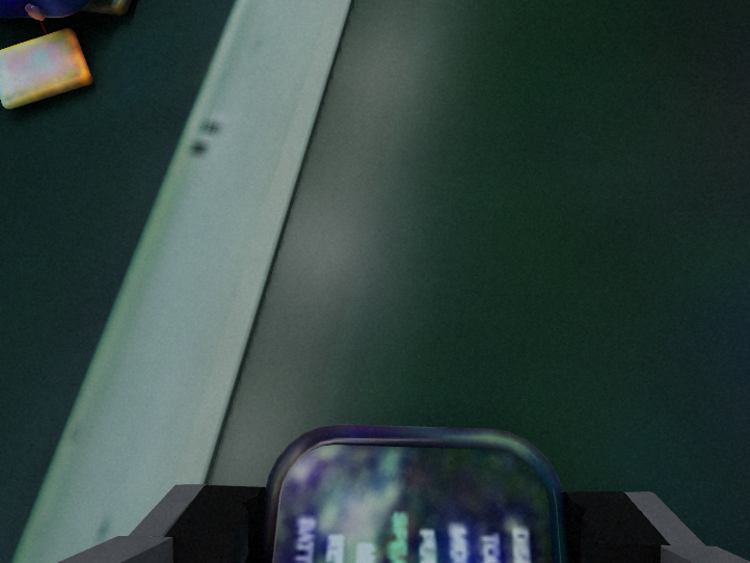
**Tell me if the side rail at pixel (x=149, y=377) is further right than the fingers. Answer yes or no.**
No

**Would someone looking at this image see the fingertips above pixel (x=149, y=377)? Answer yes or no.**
No

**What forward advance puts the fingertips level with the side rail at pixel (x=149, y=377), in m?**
0.059 meters

